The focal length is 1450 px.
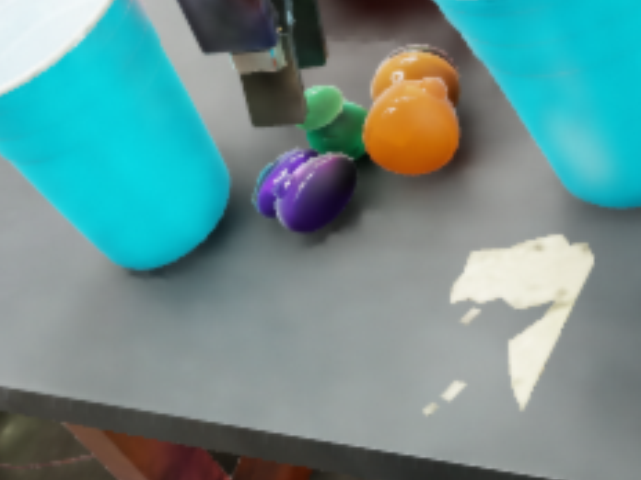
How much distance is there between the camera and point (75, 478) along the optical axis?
1660 mm

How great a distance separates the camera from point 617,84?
45.3 cm

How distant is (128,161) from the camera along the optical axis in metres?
0.561

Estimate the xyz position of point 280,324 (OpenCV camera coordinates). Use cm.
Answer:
(-1.5, 3.2, 54.5)

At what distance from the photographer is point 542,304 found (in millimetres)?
491

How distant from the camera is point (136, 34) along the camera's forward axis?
0.546m

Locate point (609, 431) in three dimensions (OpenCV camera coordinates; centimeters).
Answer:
(8.7, 5.8, 44.3)

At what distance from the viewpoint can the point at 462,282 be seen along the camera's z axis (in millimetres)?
515

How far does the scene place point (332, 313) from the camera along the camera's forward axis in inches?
21.09

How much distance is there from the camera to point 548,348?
0.476 m
